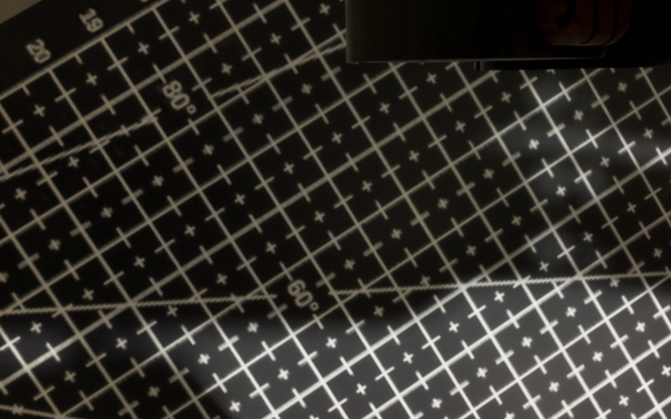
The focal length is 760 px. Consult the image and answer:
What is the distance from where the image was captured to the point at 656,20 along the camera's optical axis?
0.06 metres

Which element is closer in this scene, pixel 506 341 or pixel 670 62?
pixel 670 62

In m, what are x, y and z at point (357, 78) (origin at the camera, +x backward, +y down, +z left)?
(-0.134, -0.023, -0.004)

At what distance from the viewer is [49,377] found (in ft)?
0.42

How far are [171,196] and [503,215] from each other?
59 millimetres

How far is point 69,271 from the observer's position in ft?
0.42

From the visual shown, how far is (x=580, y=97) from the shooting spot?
0.14 m

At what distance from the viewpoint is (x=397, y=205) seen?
0.14 meters

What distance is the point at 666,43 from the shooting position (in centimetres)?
6.3

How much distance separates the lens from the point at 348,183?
0.440 feet

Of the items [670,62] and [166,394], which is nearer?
[670,62]

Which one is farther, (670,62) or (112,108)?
(112,108)

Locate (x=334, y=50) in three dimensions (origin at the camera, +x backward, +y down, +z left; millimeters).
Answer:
(-133, -28, 0)

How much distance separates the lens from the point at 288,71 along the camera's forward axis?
0.433 ft

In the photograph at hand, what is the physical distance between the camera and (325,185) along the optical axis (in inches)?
5.26

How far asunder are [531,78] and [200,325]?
74 mm

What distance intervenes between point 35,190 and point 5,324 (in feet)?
0.07

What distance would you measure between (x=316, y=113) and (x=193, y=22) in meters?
0.03

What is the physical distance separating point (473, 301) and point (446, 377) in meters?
0.01

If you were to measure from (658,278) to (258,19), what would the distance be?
0.287ft

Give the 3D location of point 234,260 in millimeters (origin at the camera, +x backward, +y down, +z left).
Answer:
(-132, 9, 17)
